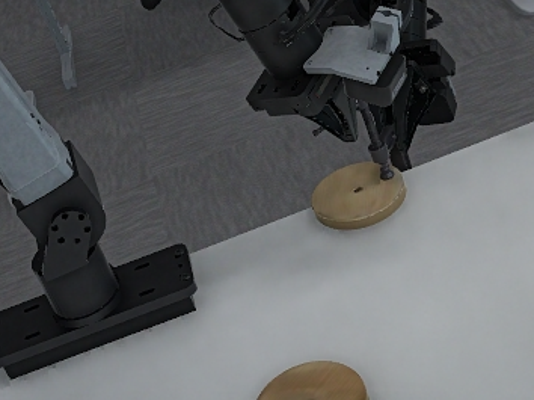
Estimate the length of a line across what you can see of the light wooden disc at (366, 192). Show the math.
Physical span ≈ 8.9 cm
Edge pixels: (313, 210), (404, 180)
Apparent span = sqrt((404 - 313)^2 + (210 - 180)^2) = 96 px
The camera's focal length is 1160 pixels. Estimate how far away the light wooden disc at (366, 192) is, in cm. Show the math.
Depth = focal length * physical span / apparent span = 1160 * 8.9 / 96 = 107.5 cm
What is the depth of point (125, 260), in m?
2.42
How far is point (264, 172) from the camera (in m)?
2.52
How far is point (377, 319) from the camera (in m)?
0.96
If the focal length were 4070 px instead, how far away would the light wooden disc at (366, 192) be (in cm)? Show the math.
Depth = focal length * physical span / apparent span = 4070 * 8.9 / 96 = 377.3 cm
